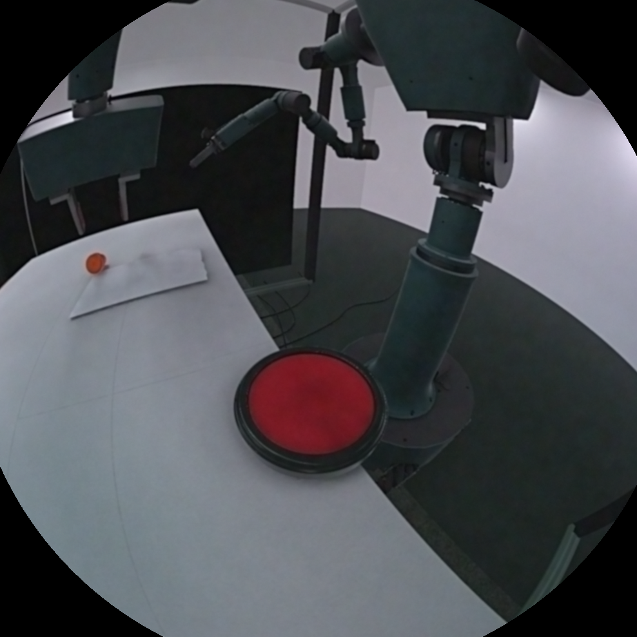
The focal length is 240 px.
Tell me how far it is between the spot at (x=305, y=426) and the white paper sheet at (x=187, y=263).
=> 8.8 in
What's the z-distance of the spot at (x=430, y=94) from the camera?
=> 9.6 in
In this picture, how far from the camera is the white paper sheet at (x=187, y=263)?
=> 9.2 in
please estimate depth for the spot at (x=102, y=273)
=> 8.4 in
depth check: the spot at (x=120, y=204) beyond the spot at (x=477, y=228)?
=> No
